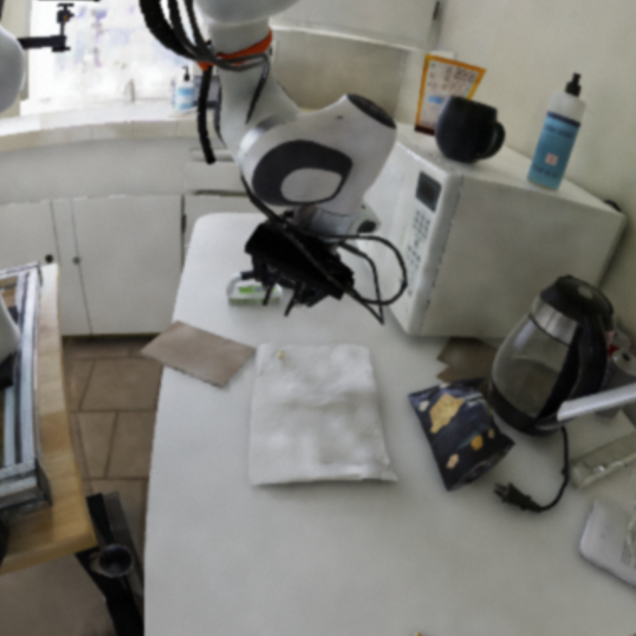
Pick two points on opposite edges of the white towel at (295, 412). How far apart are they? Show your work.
Physical size ≈ 17.6 cm
Edges: (251, 414), (377, 409)
Size in pixels = √((377 − 251)² + (414 − 409)²) = 126 px
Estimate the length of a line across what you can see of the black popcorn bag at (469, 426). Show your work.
Physical size ≈ 9.6 cm
Edges: (429, 443), (493, 417)
Size in pixels = √((493 − 429)² + (443 − 417)²) = 69 px
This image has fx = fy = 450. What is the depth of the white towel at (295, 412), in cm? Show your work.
Depth = focal length × physical size ÷ size in pixels = 450 × 17.6 ÷ 126 = 62.9 cm
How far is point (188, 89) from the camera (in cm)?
131.9
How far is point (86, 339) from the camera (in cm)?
172.3
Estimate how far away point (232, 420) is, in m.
0.58
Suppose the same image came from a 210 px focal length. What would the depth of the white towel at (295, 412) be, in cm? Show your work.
Depth = focal length × physical size ÷ size in pixels = 210 × 17.6 ÷ 126 = 29.3 cm
